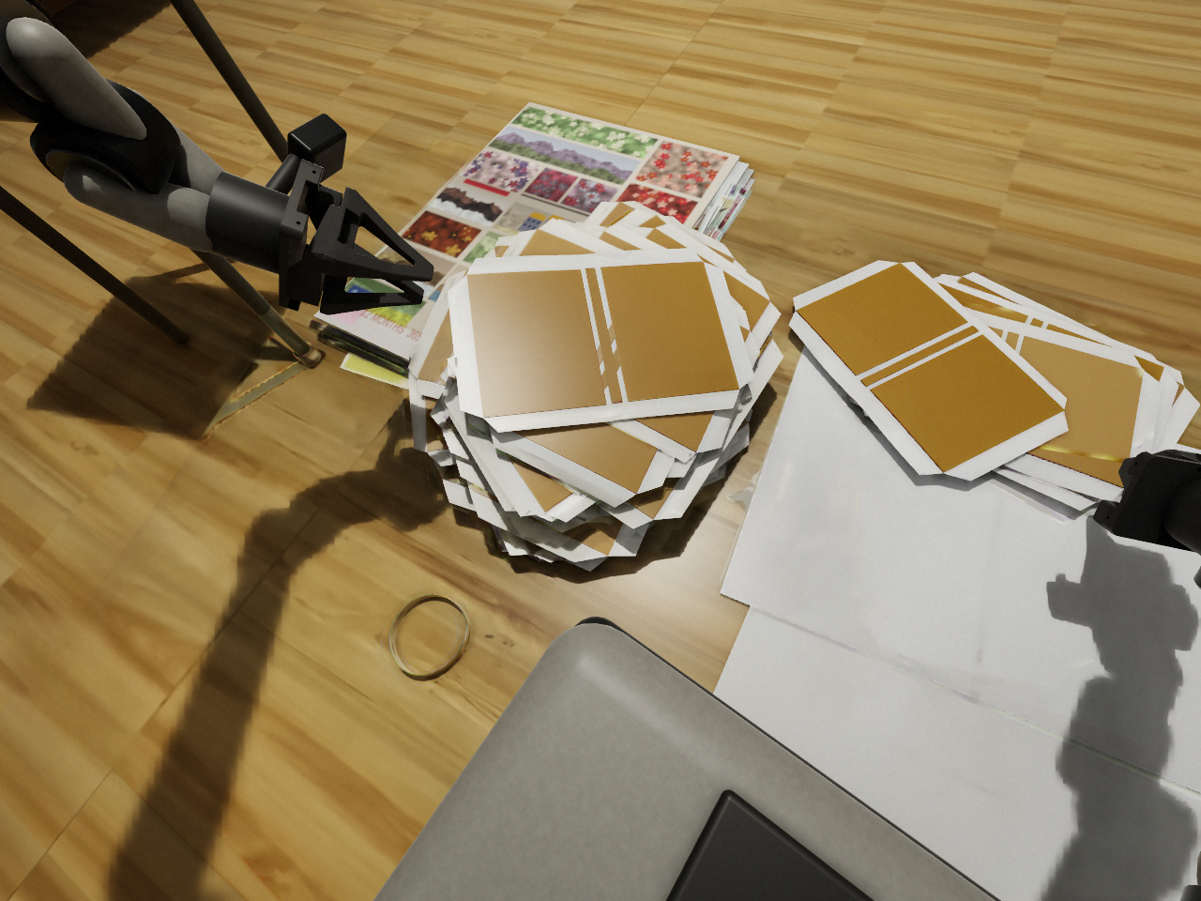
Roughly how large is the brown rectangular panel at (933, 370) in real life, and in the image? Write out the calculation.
Physical size ≈ 29.0 cm
Opposite edges: (847, 274), (1012, 458)
Size in pixels = √((1012 - 847)² + (458 - 274)²) = 247 px
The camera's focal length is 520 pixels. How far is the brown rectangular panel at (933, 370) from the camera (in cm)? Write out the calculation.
Distance from the camera = focal length × physical size / size in pixels = 520 × 29.0 / 247 = 61.1 cm
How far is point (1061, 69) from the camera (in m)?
0.833
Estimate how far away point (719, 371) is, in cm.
52.7
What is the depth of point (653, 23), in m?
1.020
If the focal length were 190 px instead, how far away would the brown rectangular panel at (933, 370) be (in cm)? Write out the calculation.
Distance from the camera = focal length × physical size / size in pixels = 190 × 29.0 / 247 = 22.3 cm
